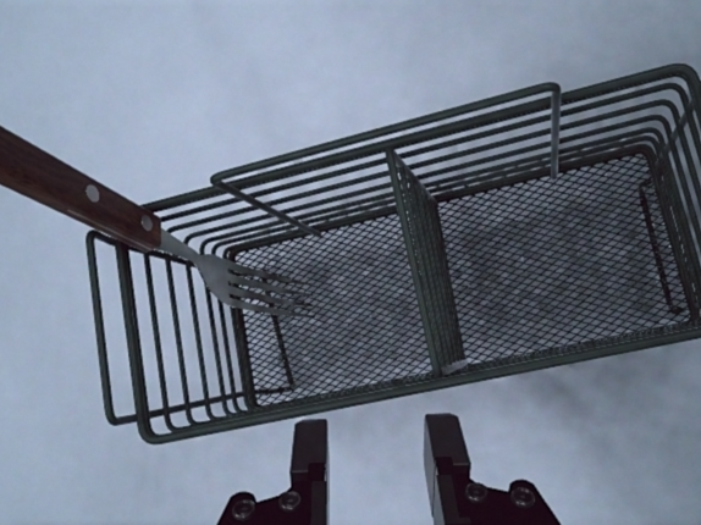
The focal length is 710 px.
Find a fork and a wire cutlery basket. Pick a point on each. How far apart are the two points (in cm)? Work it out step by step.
Fork: pixel (22, 164), depth ≈ 20.5 cm
Wire cutlery basket: pixel (429, 242), depth ≈ 28.1 cm
Difference in the image plane ≈ 12.7 cm
Depth difference = 28.1 - 20.5 = 7.6 cm
Straight-line distance = sqrt(difference in the image plane^2 + depth difference^2) = sqrt(12.7^2 + 7.6^2) = 14.8 cm
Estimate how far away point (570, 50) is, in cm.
35.4
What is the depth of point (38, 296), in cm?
41.1
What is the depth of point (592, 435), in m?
0.330
